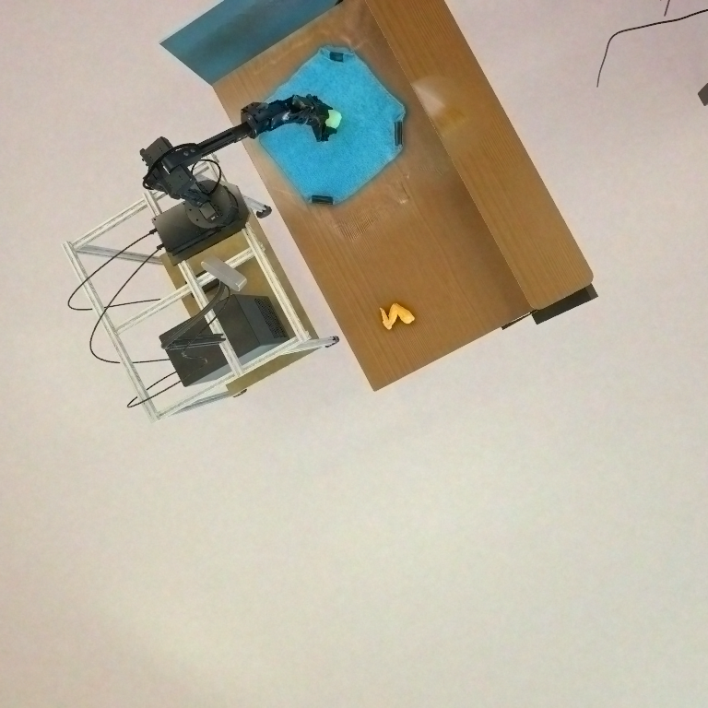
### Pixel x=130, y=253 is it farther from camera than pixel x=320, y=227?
Yes.

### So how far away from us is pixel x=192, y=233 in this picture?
Approximately 1.63 metres.

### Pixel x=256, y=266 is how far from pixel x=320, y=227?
Best guess: 0.64 metres.

